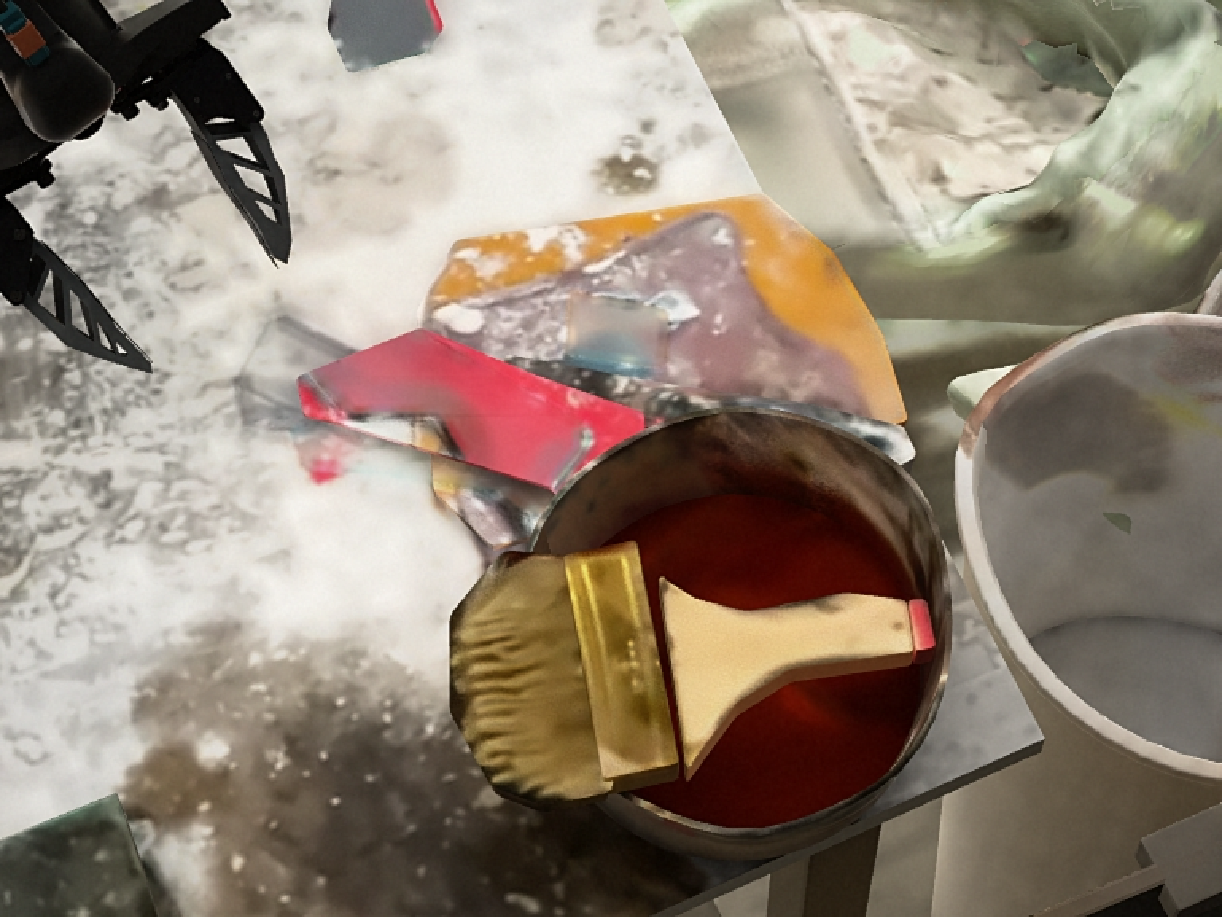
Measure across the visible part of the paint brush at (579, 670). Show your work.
Actual size ≈ 7.9 cm
Opposite edges: (448, 696), (658, 656)
Apparent size = sqrt((658 - 448)^2 + (696 - 656)^2) = 214 px
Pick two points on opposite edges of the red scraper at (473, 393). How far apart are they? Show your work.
Actual size ≈ 4.8 cm
Opposite edges: (453, 460), (485, 354)
Apparent size = sqrt((485 - 453)^2 + (460 - 354)^2) = 111 px
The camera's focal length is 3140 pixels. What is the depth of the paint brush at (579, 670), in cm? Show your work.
Distance from the camera = focal length * actual size / apparent size = 3140 * 7.9 / 214 = 115.9 cm
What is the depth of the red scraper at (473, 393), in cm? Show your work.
Distance from the camera = focal length * actual size / apparent size = 3140 * 4.8 / 111 = 135.8 cm
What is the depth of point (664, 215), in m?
1.35
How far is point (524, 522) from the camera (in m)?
1.29
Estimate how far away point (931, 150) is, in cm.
181.5
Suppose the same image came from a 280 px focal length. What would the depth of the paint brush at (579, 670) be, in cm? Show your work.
Distance from the camera = focal length * actual size / apparent size = 280 * 7.9 / 214 = 10.3 cm
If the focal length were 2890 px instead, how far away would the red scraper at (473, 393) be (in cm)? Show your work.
Distance from the camera = focal length * actual size / apparent size = 2890 * 4.8 / 111 = 125.0 cm
